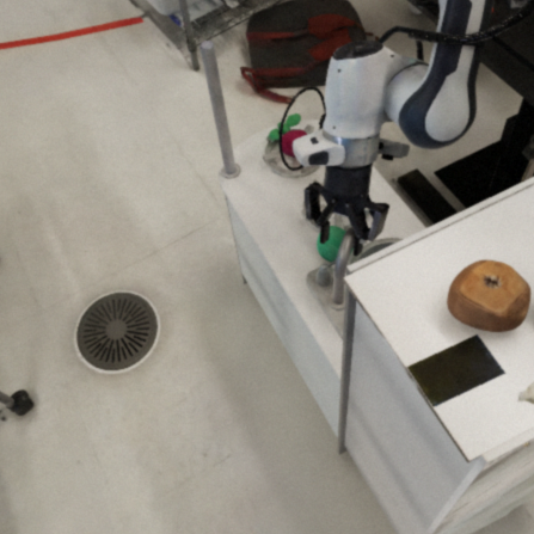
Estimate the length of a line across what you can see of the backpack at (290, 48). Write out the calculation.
True size ≈ 44.1 cm
Opposite edges: (241, 72), (359, 16)
Size in pixels = √((359 − 241)² + (72 − 16)²) = 131 px
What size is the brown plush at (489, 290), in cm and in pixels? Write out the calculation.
True size ≈ 7.5 cm
Opposite edges: (482, 330), (496, 261)
Size in pixels = √((496 − 482)² + (330 − 261)²) = 70 px
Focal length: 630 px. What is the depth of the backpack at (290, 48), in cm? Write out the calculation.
Depth = focal length × true size ÷ size in pixels = 630 × 44.1 ÷ 131 = 212.1 cm
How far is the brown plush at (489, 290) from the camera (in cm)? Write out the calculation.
Depth = focal length × true size ÷ size in pixels = 630 × 7.5 ÷ 70 = 67.5 cm
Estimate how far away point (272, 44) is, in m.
2.162
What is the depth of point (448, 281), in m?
0.746
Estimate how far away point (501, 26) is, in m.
0.752
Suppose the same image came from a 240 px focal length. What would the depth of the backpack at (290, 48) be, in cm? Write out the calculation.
Depth = focal length × true size ÷ size in pixels = 240 × 44.1 ÷ 131 = 80.8 cm
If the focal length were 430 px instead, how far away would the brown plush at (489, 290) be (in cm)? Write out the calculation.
Depth = focal length × true size ÷ size in pixels = 430 × 7.5 ÷ 70 = 46.1 cm
